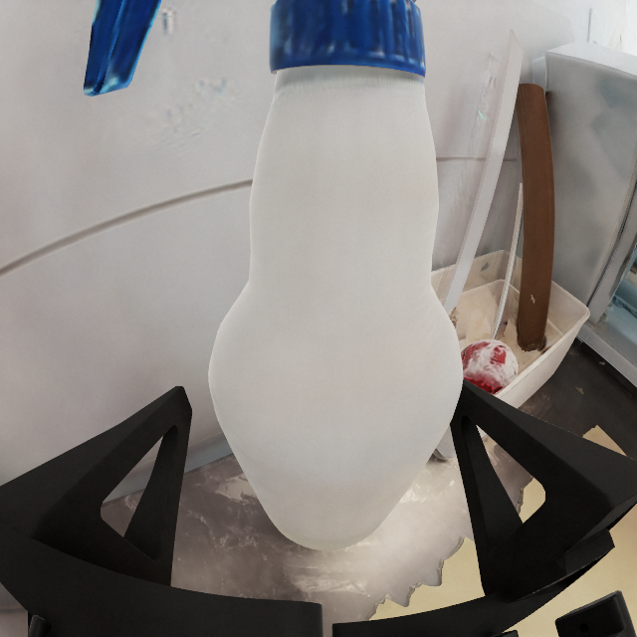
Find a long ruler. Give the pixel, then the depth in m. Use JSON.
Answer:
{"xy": [513, 81], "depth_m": 0.152}

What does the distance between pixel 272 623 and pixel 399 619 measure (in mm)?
55

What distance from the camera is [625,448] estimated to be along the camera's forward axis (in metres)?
0.192

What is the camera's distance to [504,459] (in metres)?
0.211

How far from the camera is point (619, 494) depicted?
35 millimetres

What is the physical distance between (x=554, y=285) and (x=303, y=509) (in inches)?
11.89

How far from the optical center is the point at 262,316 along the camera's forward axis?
7.3 cm

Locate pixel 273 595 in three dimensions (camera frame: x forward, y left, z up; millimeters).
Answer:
(145, 28, -174)

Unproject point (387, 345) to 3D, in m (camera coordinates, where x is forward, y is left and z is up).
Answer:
(0.068, -0.015, -0.006)

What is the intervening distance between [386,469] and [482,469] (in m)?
0.043

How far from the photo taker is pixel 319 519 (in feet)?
0.327

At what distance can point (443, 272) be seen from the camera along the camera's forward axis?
0.265m

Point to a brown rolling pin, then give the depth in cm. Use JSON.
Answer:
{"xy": [539, 150], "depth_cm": 19.3}

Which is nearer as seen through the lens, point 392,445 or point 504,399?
point 392,445

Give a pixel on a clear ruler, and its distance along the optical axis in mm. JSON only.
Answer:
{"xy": [515, 243], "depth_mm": 237}

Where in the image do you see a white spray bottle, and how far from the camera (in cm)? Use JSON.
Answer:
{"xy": [316, 357], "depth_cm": 6.7}

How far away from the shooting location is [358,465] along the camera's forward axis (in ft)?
0.231

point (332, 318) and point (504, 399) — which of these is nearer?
point (332, 318)

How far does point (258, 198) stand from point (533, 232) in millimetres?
256

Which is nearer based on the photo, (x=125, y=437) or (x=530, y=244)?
(x=125, y=437)

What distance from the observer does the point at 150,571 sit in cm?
6.4
